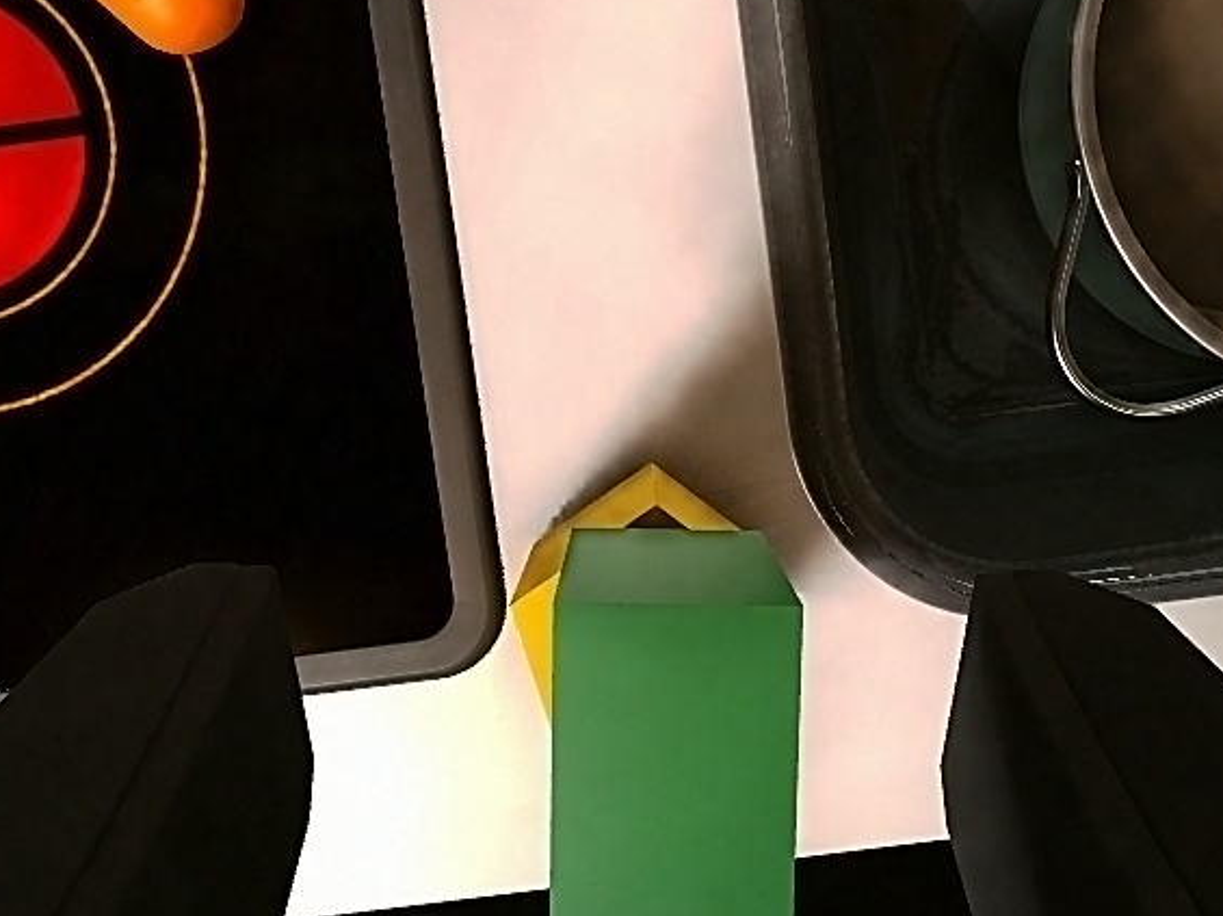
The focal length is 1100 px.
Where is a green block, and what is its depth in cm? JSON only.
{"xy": [711, 728], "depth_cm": 11.6}
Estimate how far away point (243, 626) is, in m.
0.074
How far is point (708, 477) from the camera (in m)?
0.192
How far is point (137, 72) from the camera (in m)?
0.183
